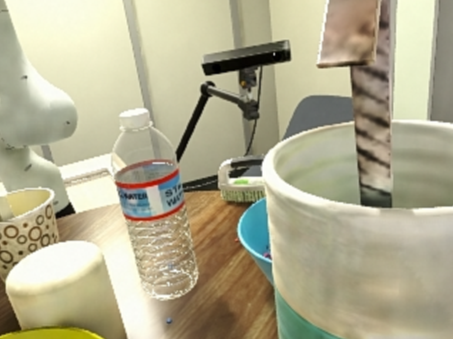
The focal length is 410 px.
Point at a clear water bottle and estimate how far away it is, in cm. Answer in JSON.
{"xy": [138, 194], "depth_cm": 37.5}
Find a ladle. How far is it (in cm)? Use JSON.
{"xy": [355, 19], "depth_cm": 9.2}
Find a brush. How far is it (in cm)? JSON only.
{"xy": [232, 191], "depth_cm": 63.6}
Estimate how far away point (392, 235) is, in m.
0.158
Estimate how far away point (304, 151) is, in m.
0.257
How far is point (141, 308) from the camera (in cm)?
42.4
